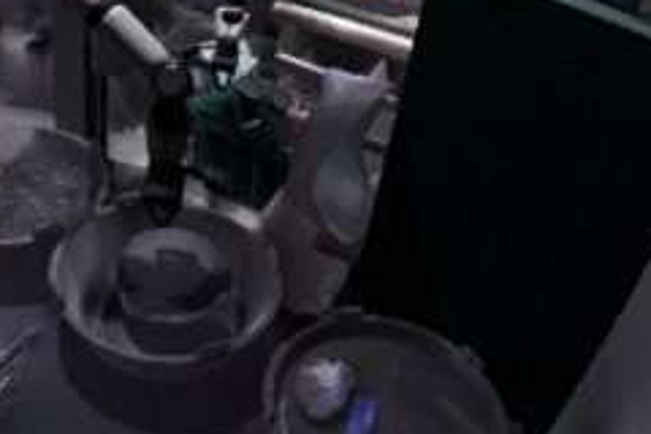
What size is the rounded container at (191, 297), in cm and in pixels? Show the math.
True span: about 20.8 cm
Edge pixels: (116, 276), (233, 276)
Span in the image = 233 - 116 = 117 px
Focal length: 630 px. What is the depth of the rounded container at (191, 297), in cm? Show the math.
Depth = focal length * true span / span in the image = 630 * 20.8 / 117 = 112.0 cm
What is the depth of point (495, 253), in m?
1.03
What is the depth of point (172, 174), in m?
0.97
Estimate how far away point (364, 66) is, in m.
2.39
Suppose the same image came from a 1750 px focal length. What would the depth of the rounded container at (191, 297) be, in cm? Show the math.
Depth = focal length * true span / span in the image = 1750 * 20.8 / 117 = 311.1 cm
